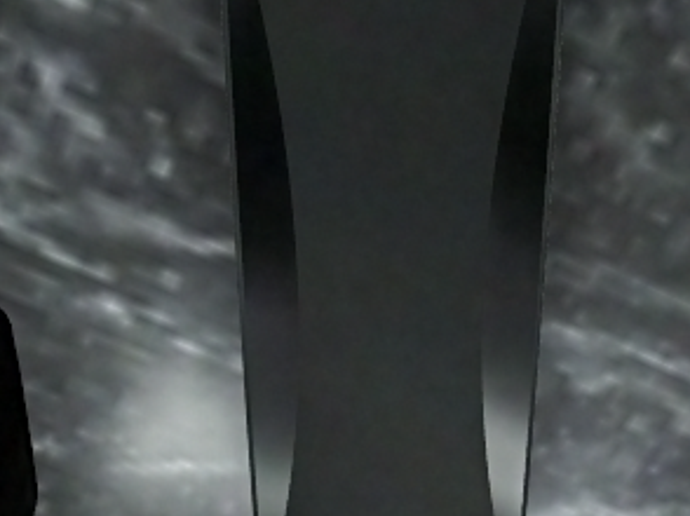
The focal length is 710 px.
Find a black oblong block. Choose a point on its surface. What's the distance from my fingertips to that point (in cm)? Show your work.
Where the fingertips would meet: at (411, 369), depth ≈ 7.6 cm
Black oblong block: at (383, 160), depth ≈ 9.6 cm
Ahead = object depth - fingertip depth = 9.6 - 7.6 = 2.0 cm
Right of the fingertips ≈ -0.3 cm
Down from the fingertips ≈ -2.4 cm
Total distance = sqrt(ahead^2 + right^2 + down^2) = sqrt(2.0^2 + (-0.3)^2 + (-2.4)^2) = 3.1 cm
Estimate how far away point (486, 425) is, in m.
0.108
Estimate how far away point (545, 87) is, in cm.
9.2
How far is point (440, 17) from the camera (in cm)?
9.0
